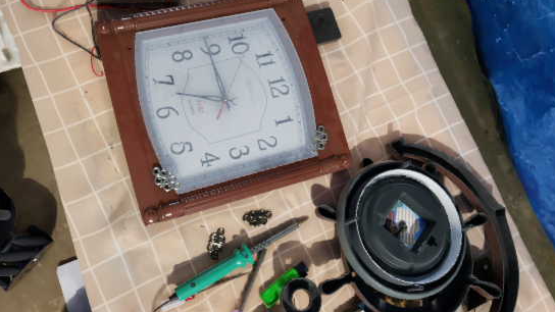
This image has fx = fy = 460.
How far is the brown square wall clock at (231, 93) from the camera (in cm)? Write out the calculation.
True size ≈ 32.1 cm
Edge pixels: (117, 124), (324, 68)
Size in the image = √((324 - 117)² + (124 - 68)²) = 214 px
Distance from the camera = focal length · true size / size in the image = 460 · 32.1 / 214 = 69.0 cm
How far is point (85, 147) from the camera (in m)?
0.64
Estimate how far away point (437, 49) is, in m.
1.46
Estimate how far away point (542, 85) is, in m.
1.33
